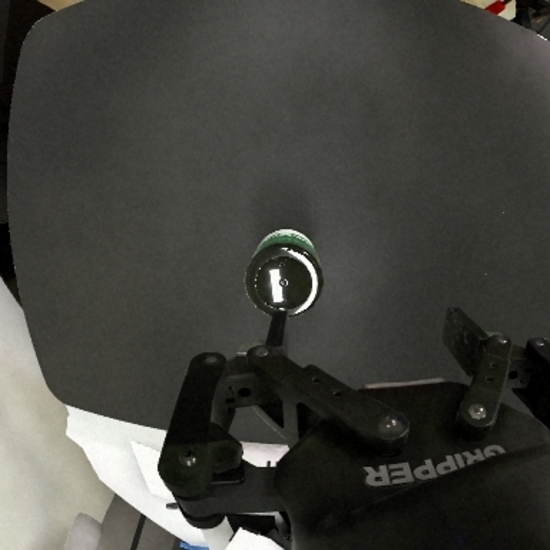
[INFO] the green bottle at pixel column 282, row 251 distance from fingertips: 9 centimeters
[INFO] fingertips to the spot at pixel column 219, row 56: 32 centimeters
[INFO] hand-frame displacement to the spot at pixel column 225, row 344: left by 14 centimeters / down by 14 centimeters / forward by 19 centimeters
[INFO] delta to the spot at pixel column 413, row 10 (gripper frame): right by 10 centimeters / up by 30 centimeters / forward by 20 centimeters
